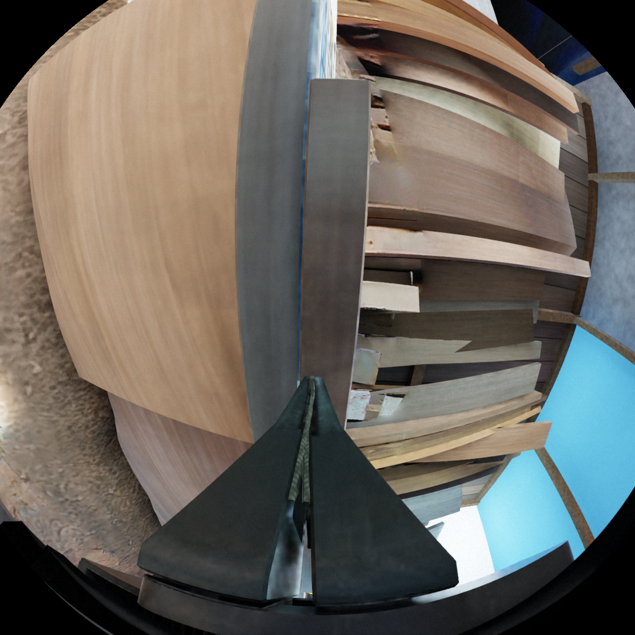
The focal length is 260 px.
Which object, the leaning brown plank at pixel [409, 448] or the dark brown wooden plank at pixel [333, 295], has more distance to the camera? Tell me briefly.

The leaning brown plank sits farther back.

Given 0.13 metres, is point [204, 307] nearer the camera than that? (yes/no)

No

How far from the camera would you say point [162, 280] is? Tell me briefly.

It's about 0.209 metres away.

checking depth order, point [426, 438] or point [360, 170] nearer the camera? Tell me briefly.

Pretty sure it's point [360, 170].

